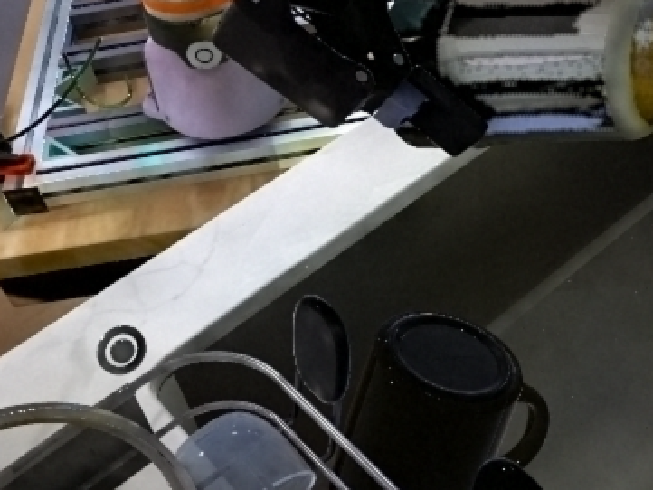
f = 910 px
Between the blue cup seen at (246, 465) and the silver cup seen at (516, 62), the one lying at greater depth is the blue cup.
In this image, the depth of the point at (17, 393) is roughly 587 millimeters.
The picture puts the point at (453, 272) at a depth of 766 millimeters.
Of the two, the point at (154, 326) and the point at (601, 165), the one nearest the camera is the point at (154, 326).
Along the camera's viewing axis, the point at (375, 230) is 670 millimeters out.
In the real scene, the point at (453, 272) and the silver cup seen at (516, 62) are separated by 449 millimeters, point to point.
